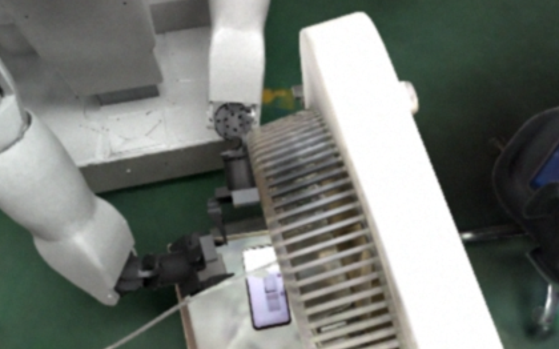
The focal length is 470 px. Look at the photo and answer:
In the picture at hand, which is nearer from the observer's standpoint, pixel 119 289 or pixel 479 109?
pixel 119 289

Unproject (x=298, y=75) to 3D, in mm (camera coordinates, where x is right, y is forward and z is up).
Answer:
(55, 1325, 277)

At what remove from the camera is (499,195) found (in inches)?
34.41

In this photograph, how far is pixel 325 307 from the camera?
1.094 ft

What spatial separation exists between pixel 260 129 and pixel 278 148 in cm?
5.4

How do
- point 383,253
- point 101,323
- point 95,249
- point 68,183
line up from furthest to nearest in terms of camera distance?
1. point 101,323
2. point 95,249
3. point 68,183
4. point 383,253

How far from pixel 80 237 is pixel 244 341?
424 mm

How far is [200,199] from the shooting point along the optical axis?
1.20m

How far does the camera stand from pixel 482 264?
3.926ft

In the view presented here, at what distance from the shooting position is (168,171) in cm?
110.7

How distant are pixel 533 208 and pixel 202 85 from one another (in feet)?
2.28

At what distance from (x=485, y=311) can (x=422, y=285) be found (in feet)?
0.14

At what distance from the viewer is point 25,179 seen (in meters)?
0.55

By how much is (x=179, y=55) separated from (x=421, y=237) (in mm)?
863

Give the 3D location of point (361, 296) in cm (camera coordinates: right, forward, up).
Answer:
(5.9, 33.2, -8.7)

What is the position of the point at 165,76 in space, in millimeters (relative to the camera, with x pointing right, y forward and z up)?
(-246, 1038, 212)

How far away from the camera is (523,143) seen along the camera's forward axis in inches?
34.28

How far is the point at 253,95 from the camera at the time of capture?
78.9cm

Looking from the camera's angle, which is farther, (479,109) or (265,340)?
(479,109)

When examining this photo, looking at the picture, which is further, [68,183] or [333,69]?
[68,183]

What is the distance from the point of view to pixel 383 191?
1.045 feet

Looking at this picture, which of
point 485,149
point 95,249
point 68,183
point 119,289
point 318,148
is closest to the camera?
point 318,148

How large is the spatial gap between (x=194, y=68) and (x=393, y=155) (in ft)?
2.62
